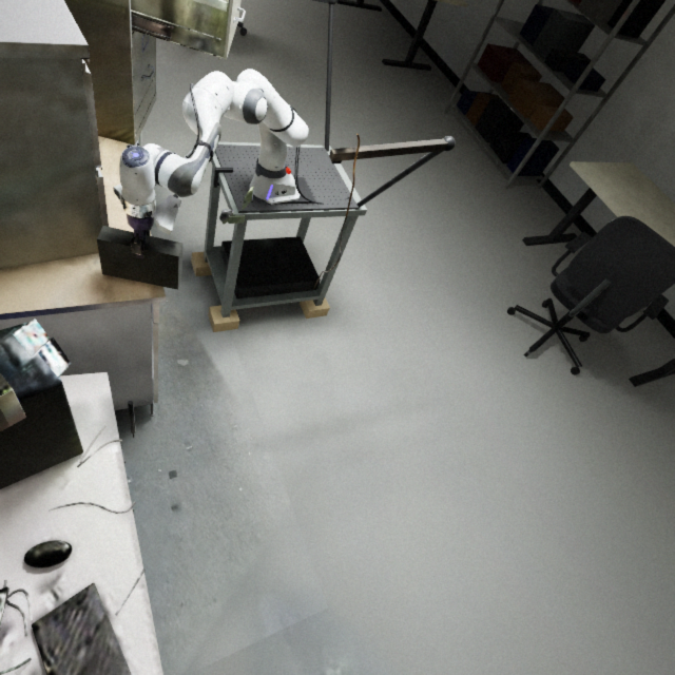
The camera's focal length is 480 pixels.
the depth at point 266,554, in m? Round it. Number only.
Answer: 2.0
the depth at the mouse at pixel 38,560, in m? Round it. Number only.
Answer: 1.2
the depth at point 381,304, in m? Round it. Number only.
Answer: 3.1
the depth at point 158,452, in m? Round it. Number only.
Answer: 2.2
